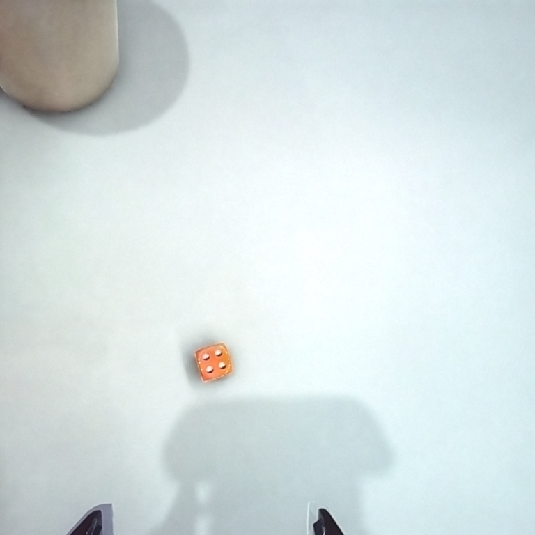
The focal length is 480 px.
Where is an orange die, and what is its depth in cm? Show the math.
Position in the image: (214, 367)
Edge pixels: (197, 366), (229, 357)
Size in the image = sqrt((229 - 197)^2 + (366 - 357)^2) = 33 px
Physical size ≈ 1.2 cm
Depth = focal length * physical size / size in the image = 480 * 1.2 / 33 = 17.5 cm
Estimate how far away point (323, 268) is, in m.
0.208
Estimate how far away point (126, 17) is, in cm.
22.7
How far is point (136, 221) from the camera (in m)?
0.201
